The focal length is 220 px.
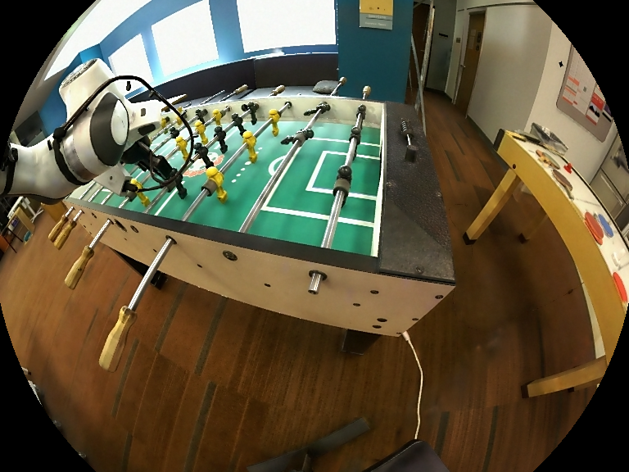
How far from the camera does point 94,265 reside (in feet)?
4.366

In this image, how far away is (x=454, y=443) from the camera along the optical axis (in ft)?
1.877

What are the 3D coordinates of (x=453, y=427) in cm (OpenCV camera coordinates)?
(67.5, 92.9, 63.3)

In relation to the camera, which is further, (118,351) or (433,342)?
(433,342)

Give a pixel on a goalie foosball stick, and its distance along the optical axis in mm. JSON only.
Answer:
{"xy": [341, 193], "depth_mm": 412}

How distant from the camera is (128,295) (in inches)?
45.71

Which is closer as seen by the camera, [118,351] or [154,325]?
[118,351]

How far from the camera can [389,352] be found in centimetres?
93.8

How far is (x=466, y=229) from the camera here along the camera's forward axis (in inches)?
54.42

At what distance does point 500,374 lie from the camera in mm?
738

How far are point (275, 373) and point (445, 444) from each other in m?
0.942

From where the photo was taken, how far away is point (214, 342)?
39.31 inches

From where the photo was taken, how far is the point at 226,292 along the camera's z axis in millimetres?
540

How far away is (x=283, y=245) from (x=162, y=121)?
3.831ft

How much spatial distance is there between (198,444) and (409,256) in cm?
127.2

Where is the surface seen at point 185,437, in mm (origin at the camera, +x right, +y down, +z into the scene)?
(-653, 1018, 648)

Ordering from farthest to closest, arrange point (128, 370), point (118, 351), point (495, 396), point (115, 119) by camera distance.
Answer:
point (128, 370), point (495, 396), point (118, 351), point (115, 119)

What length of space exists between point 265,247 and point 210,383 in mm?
1017
